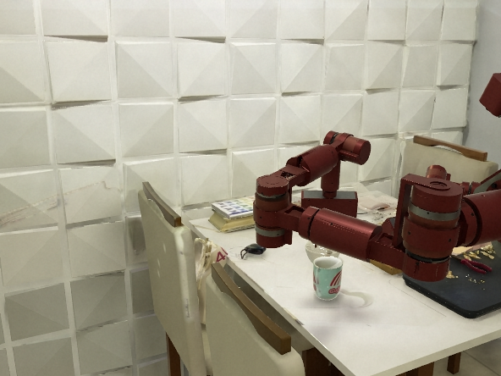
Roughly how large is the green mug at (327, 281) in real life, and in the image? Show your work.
True span ≈ 12.4 cm
Edges: (327, 256), (327, 299)
Apparent span = 299 − 256 = 43 px
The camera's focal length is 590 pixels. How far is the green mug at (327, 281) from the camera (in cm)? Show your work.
Distance = focal length × true span / apparent span = 590 × 12.4 / 43 = 170.1 cm
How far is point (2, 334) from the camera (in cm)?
202.1
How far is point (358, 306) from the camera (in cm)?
163.3
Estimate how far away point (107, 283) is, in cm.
216.3
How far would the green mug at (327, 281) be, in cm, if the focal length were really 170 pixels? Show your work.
Distance = focal length × true span / apparent span = 170 × 12.4 / 43 = 49.0 cm
